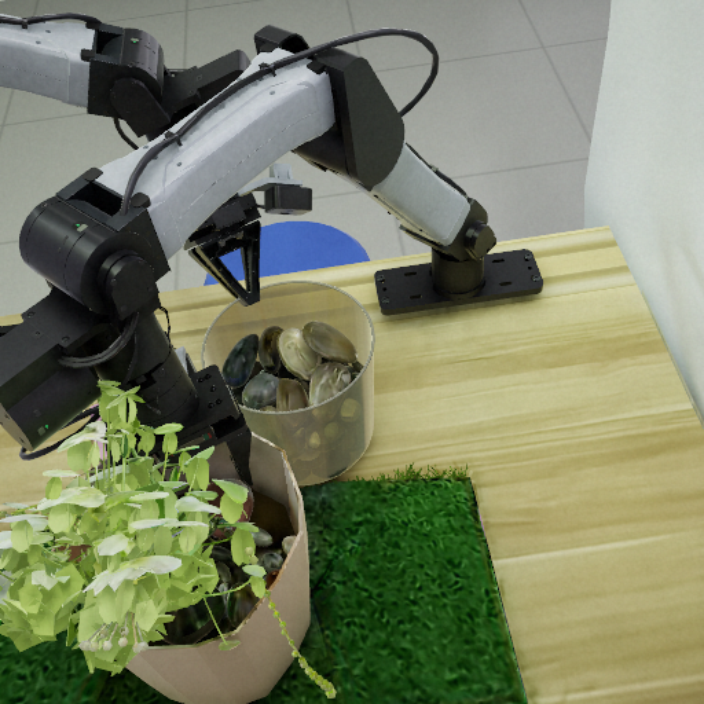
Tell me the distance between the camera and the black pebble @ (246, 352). 844 millimeters
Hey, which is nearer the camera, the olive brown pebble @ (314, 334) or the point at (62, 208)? the point at (62, 208)
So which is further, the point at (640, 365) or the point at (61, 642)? the point at (640, 365)
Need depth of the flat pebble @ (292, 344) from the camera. 851 millimeters
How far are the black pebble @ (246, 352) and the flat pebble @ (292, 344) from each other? 47 millimeters
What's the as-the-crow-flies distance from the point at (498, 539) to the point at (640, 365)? 276 millimeters
